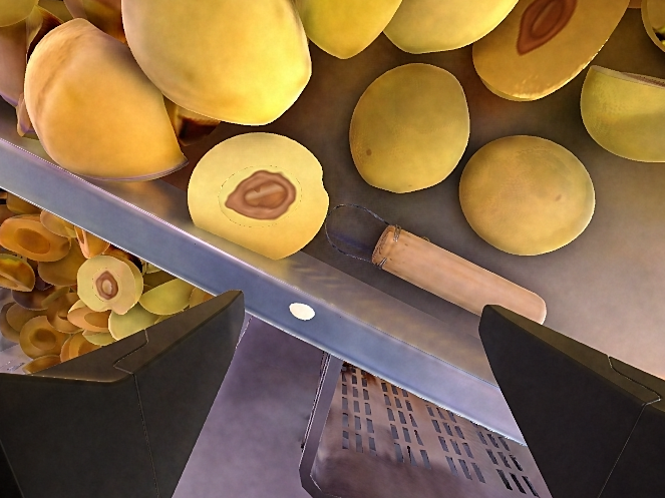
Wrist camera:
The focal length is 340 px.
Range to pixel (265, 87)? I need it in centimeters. Close to 12.7 cm.
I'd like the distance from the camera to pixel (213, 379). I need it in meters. Estimated at 0.086 m.
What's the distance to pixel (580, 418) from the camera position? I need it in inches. Somewhere near 2.7 in.
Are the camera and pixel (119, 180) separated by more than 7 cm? yes
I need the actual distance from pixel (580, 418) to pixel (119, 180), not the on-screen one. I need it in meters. Around 0.179 m, point to point.
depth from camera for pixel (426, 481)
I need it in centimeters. 39.3 cm from the camera.
